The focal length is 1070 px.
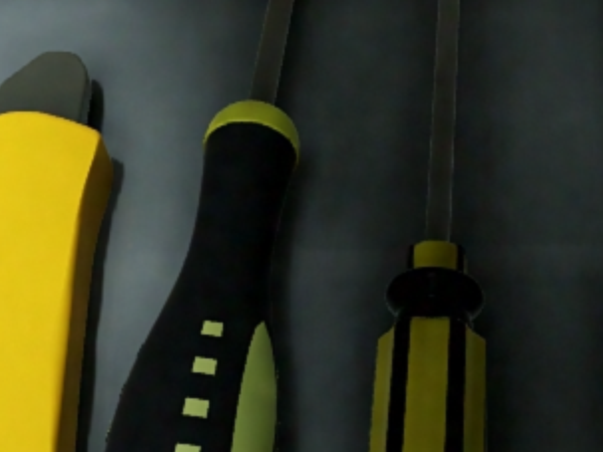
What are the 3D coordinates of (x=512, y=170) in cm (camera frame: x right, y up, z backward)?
(4.6, 1.2, -22.7)

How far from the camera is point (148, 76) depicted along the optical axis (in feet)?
0.845

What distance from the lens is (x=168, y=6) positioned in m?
0.271

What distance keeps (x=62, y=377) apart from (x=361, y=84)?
96 mm

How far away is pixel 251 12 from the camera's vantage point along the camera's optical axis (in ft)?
0.871

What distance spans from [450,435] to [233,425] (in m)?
0.035

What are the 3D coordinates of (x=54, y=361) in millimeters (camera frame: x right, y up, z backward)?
(-44, -24, -198)

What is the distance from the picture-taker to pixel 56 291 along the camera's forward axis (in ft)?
0.678

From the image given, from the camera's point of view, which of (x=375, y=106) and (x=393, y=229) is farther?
(x=375, y=106)

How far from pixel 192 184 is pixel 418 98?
0.055 meters

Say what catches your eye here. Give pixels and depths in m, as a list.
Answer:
- yellow utility knife (4,295): 0.207 m

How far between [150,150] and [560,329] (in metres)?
0.100

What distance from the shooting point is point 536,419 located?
0.636 feet

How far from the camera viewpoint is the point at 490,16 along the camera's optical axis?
254 millimetres

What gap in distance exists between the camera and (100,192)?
23.0 cm

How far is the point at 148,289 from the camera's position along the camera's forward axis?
22.2 centimetres
